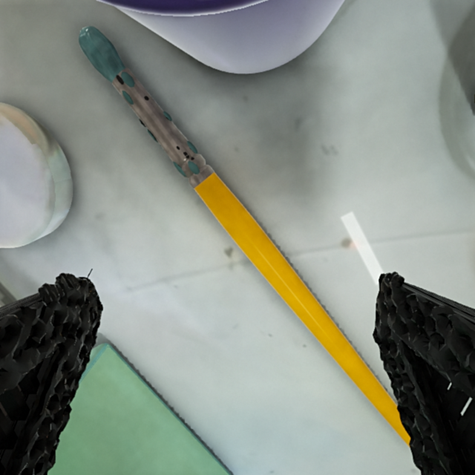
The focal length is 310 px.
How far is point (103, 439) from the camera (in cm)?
15.3
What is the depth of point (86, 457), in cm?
14.2
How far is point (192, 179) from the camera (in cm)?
13.4
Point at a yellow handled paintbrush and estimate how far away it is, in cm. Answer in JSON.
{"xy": [187, 159], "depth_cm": 13.2}
